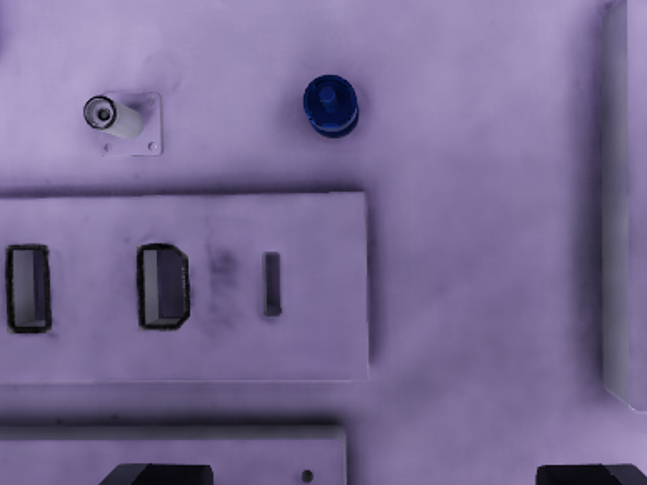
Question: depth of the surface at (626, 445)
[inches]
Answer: 5.3

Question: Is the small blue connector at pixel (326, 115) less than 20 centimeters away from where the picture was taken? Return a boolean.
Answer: True

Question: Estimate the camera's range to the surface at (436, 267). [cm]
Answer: 13.7

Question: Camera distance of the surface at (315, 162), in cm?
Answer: 13.9

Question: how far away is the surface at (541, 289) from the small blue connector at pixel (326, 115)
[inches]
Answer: 3.0

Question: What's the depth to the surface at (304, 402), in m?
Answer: 0.143

